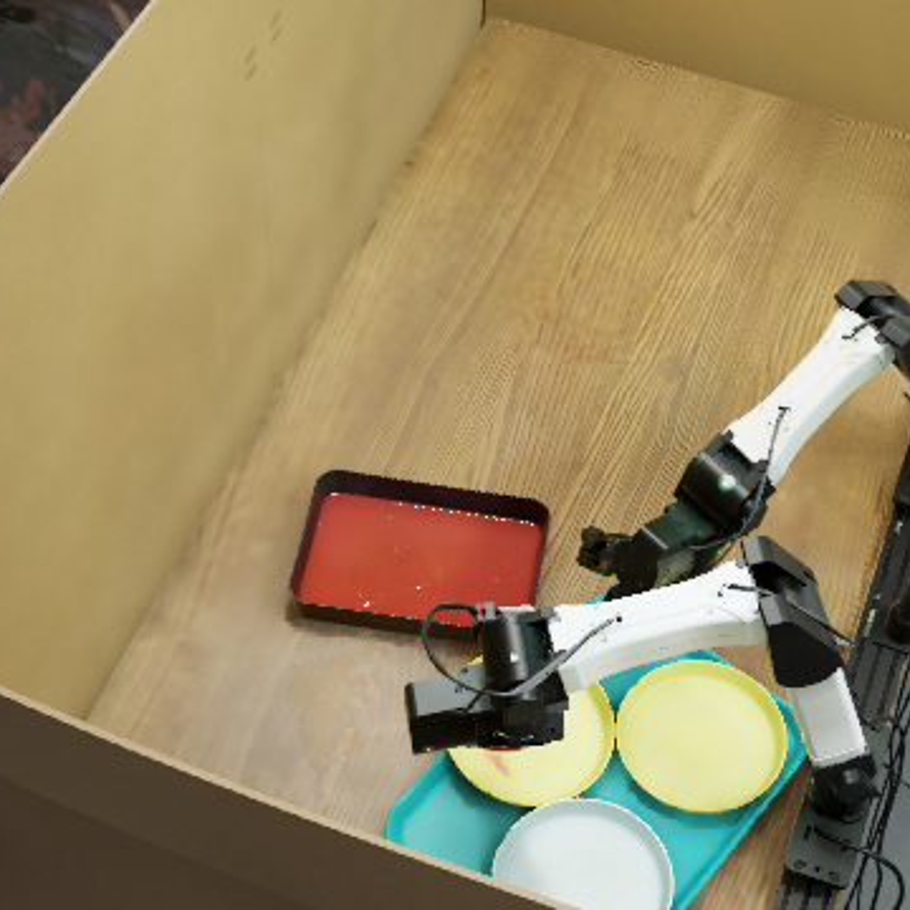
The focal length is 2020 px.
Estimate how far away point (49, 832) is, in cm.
138.1
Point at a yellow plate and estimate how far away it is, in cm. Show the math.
Position in the image: (703, 744)
Opposite edges: (616, 736), (786, 736)
Apparent size = 786 - 616 = 170 px
Actual size ~ 18.2 cm
Depth = focal length * actual size / apparent size = 2020 * 18.2 / 170 = 216.3 cm
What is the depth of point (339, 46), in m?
2.25
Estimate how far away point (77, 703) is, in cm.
208.1
